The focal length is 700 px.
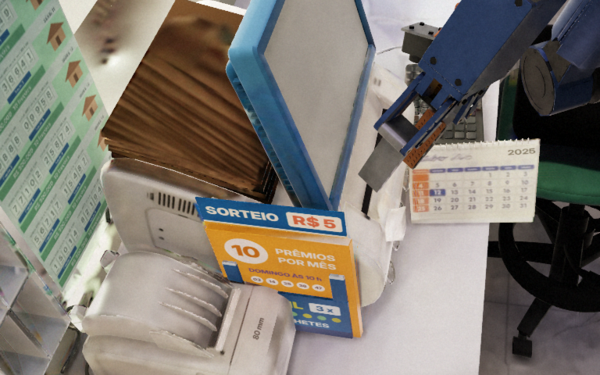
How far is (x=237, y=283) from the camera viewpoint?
0.97 m

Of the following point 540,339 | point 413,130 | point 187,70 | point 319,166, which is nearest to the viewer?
point 413,130

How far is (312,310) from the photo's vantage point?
986 millimetres

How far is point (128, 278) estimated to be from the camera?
90.5cm

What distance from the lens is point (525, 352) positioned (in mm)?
1824

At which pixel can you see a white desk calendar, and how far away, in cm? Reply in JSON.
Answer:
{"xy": [508, 181], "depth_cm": 108.8}

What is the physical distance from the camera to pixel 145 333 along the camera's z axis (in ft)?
2.94

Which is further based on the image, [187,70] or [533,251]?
[533,251]

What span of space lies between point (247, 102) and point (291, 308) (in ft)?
1.20

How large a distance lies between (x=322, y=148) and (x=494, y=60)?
40.0cm

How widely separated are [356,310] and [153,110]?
386 mm

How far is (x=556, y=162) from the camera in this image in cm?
150.3

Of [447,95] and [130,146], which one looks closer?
[447,95]

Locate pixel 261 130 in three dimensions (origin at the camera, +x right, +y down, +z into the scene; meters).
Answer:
(-0.043, -0.063, 0.768)

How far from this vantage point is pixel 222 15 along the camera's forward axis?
1039 mm

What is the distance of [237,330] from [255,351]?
1.45 inches

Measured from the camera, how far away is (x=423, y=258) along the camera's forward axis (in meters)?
1.11

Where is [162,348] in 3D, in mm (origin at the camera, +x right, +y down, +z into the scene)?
(-179, 209, 906)
